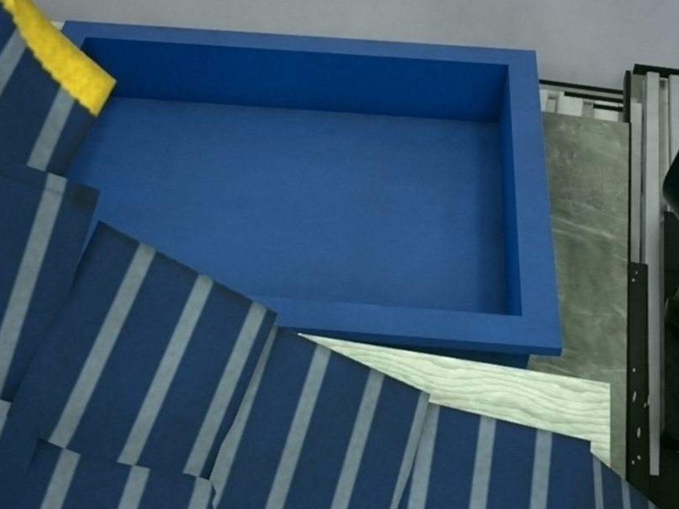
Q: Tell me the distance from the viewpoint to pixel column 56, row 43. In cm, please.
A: About 36.9 centimetres.
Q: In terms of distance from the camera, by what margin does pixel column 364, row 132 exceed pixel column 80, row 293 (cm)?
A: About 42.7 centimetres.
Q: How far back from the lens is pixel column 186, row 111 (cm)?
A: About 81.7 centimetres.
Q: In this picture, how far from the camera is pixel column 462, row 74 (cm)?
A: About 78.4 centimetres.
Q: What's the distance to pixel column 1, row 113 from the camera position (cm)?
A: About 35.8 centimetres.
